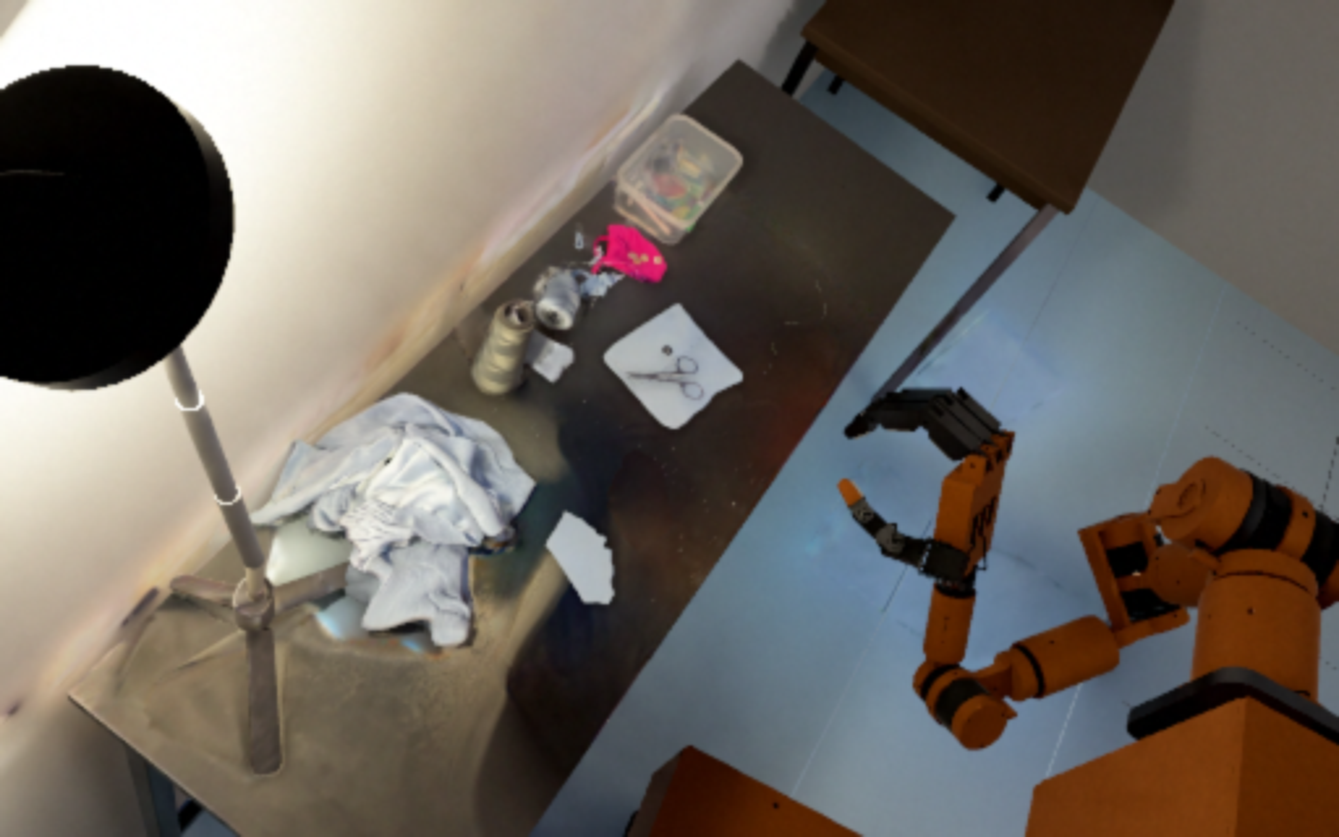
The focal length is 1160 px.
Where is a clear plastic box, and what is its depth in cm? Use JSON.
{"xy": [660, 231], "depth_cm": 144.1}
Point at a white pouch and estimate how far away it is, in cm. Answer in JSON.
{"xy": [662, 343], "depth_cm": 136.7}
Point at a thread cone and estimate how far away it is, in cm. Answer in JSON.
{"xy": [508, 330], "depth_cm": 117.3}
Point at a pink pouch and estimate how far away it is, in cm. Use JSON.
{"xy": [615, 247], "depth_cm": 141.5}
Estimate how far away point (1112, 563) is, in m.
1.446
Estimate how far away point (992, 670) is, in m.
1.382
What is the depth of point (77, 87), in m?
0.442
